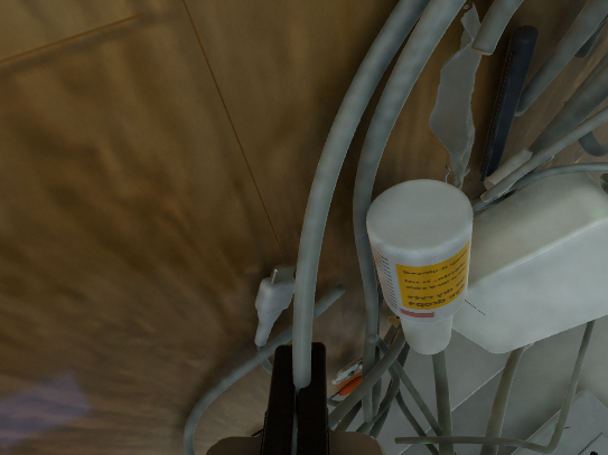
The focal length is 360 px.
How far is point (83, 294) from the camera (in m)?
0.072
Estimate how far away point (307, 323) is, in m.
0.082
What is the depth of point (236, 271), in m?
0.095
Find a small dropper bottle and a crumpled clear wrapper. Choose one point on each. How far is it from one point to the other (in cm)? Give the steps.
Small dropper bottle: at (403, 215), depth ≈ 8.9 cm
Crumpled clear wrapper: at (455, 67), depth ≈ 8.1 cm
Offset in the image plane ≈ 3.4 cm
Depth offset = 8.9 - 8.1 = 0.8 cm
Total distance = √(offset in the image plane² + depth offset²) = √(3.4² + 0.8²) = 3.5 cm
